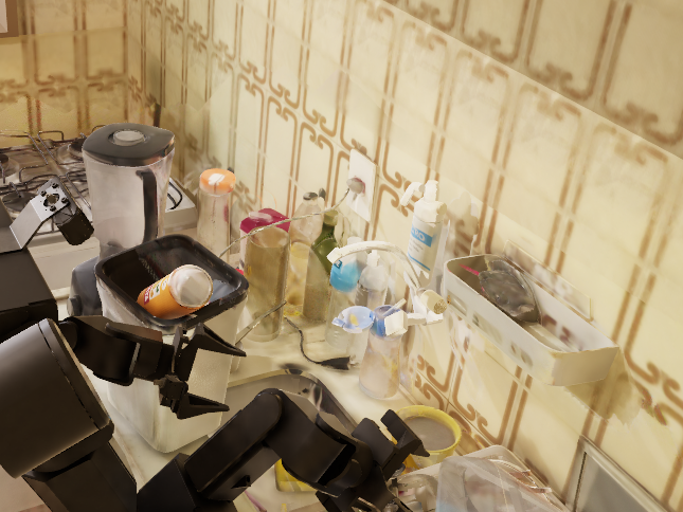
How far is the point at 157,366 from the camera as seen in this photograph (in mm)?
1290

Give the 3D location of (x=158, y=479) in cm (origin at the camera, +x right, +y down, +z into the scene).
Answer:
(-22.2, 27.2, 113.8)

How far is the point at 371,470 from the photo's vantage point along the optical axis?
44.55 inches

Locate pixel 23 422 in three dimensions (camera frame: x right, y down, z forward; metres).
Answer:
(-0.287, 0.151, 0.837)

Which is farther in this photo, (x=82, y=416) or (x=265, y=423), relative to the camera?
(x=265, y=423)

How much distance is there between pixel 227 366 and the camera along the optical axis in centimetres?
154.9

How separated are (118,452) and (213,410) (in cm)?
33.6

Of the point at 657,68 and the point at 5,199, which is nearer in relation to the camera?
the point at 657,68

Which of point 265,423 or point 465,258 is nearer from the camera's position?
point 265,423

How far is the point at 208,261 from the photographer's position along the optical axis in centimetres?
155.7

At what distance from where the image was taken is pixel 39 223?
3.301ft

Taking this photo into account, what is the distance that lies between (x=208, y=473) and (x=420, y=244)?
0.562m

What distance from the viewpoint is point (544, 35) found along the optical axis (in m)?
1.312

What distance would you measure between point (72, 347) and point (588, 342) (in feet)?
2.343

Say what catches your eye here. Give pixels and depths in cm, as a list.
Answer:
- steel wool scourer (505,288): 142.5 cm
- white wall caddy (542,358): 128.9 cm

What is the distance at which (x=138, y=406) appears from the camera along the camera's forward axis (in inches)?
61.16

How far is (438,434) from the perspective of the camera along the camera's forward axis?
159.0 cm

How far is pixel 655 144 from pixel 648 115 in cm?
3.6
